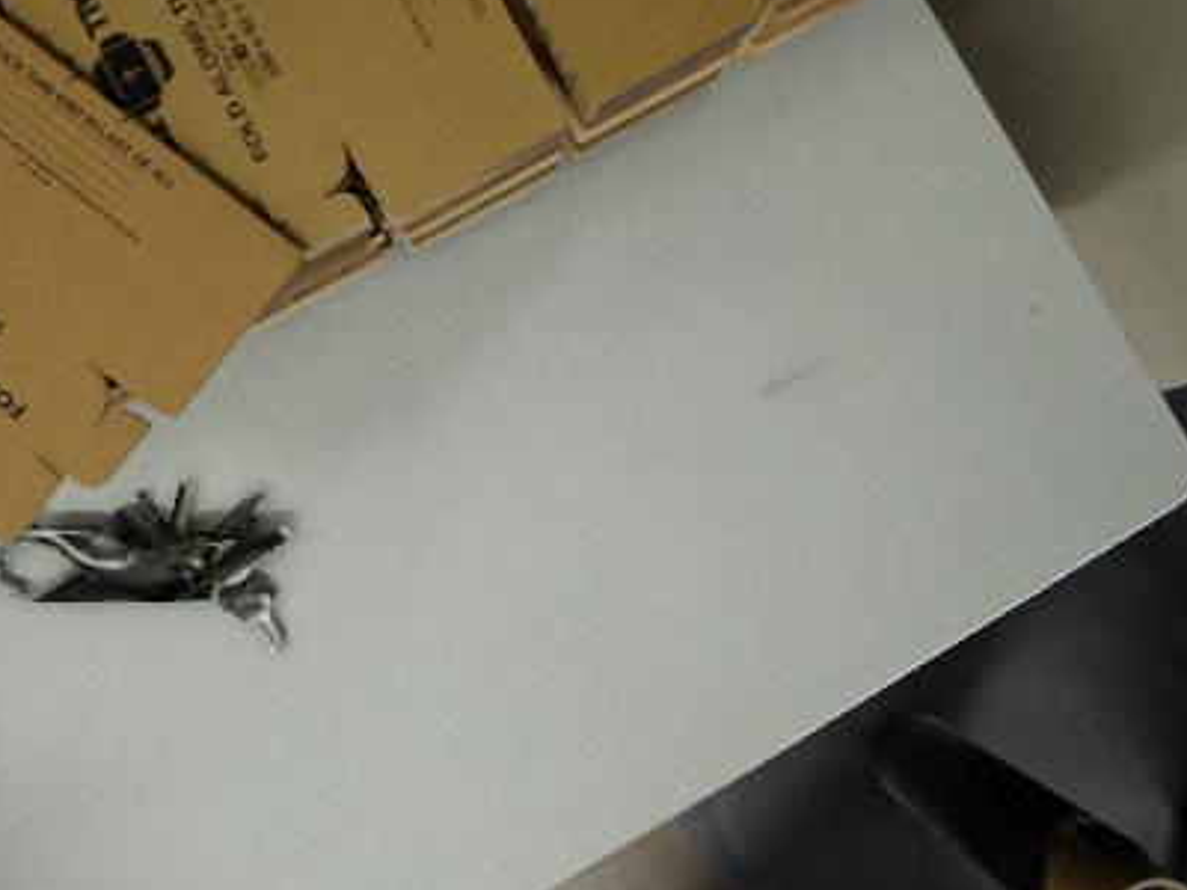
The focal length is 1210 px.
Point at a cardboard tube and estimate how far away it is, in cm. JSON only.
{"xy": [1084, 855], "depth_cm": 102.4}
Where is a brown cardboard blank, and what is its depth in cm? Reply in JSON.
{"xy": [4, 170], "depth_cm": 59.1}
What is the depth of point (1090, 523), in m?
0.77
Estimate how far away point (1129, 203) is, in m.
1.11
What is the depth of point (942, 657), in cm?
150.8
